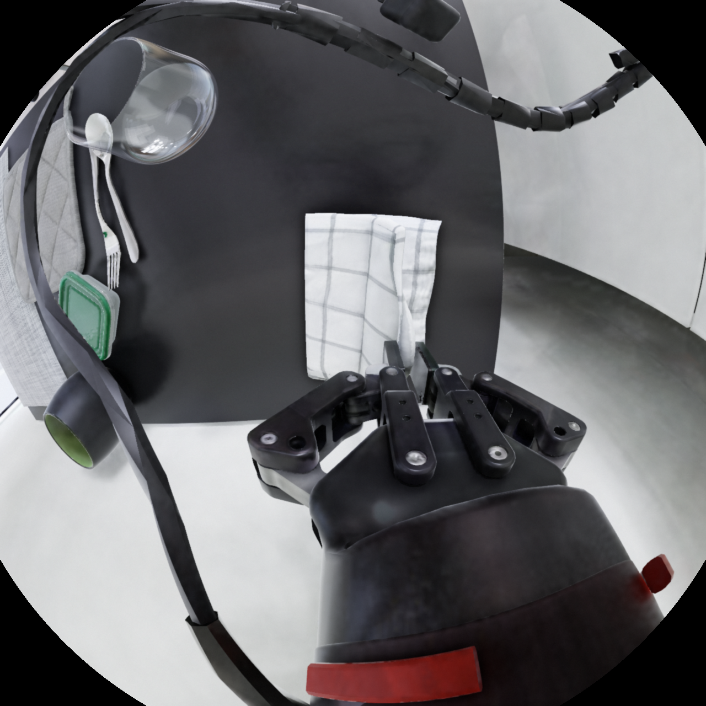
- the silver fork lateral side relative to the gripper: left
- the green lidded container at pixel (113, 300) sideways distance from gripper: left: 27 cm
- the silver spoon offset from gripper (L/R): left: 24 cm
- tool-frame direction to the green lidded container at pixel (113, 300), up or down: up
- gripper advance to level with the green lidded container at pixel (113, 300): 6 cm
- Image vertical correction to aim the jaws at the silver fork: up
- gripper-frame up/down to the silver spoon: up: 9 cm
